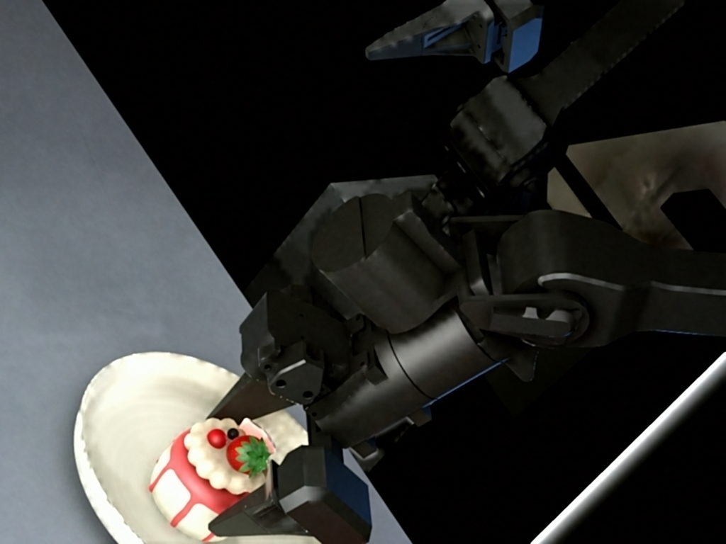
What's the depth to the surface at (53, 489) (centimeters)? Format: JSON
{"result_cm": 122}
What's the depth to the surface at (7, 460) (centimeters)? Format: JSON
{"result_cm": 122}
What's the depth to the surface at (222, 109) (centimeters)? Format: JSON
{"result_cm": 312}
What's the depth to the surface at (516, 345) (centimeters)? Format: JSON
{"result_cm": 120}
What's the depth to the surface at (464, 333) (centimeters)? Format: JSON
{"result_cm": 118}
